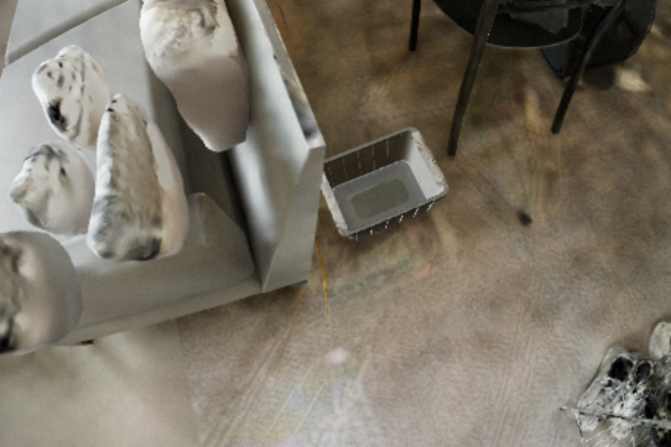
width of the plastic storage box @ [353, 195] (inches): 13.1
camera-to-plastic storage box @ [353, 195] distance (inches): 51.9
the shoe rack @ [660, 424] camera range (inches): 17.5
